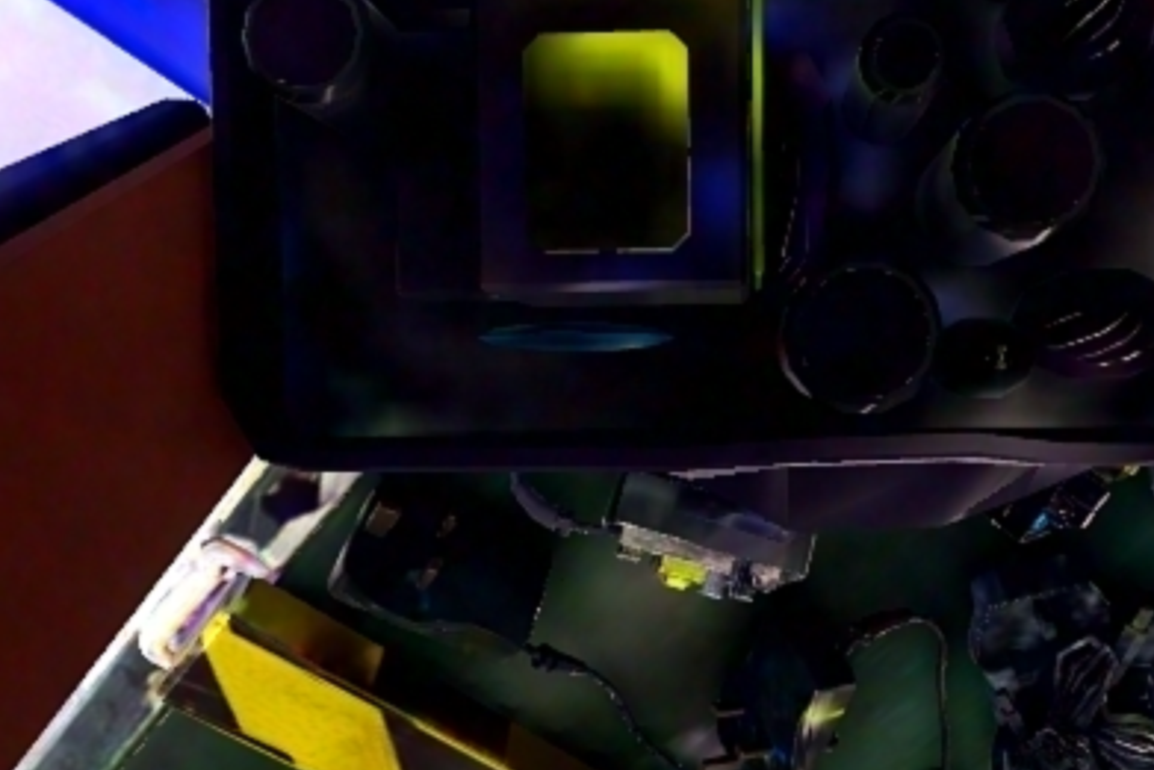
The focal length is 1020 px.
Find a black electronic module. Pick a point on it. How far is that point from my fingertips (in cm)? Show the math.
Where the fingertips would meet: at (720, 275), depth ≈ 8.4 cm
Black electronic module: at (435, 544), depth ≈ 37.1 cm
Forward = object depth - fingertip depth = 37.1 - 8.4 = 28.7 cm
Right of the fingertips ≈ -9.7 cm
Down from the fingertips ≈ 5.3 cm
Total distance = sqrt(forward^2 + right^2 + down^2) = sqrt(28.7^2 + (-9.7)^2 + 5.3^2) = 30.8 cm
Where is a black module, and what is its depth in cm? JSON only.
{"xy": [441, 240], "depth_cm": 7.2}
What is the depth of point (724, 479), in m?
0.085
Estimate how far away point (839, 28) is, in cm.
7.5
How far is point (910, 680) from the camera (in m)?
0.453
